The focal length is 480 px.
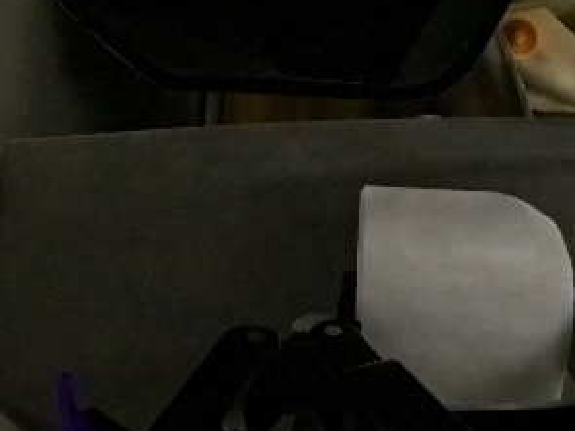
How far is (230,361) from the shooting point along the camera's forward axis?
0.105 m

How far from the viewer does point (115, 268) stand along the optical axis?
0.232 m

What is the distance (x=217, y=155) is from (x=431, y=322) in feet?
0.425

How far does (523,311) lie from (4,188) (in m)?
0.253

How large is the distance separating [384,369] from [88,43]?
416 millimetres

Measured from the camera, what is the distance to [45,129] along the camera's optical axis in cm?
36.6

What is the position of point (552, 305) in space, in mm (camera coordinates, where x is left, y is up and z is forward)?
(-72, -27, 118)

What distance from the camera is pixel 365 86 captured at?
0.267 m

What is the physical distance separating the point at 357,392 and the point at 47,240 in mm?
205

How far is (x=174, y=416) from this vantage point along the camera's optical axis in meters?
0.086

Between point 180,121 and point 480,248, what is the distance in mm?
602

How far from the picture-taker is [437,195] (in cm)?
15.0

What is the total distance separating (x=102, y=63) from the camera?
435mm

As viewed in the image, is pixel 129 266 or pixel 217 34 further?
pixel 217 34

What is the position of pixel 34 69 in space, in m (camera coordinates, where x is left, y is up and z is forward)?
(0.204, 0.107, 0.334)

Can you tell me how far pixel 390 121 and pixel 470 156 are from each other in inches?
1.58

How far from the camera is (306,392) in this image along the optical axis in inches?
4.59

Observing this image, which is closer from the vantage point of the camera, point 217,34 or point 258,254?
point 258,254

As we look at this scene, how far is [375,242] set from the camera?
0.129 m

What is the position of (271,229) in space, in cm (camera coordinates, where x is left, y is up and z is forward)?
(0.7, -0.6, 21.6)
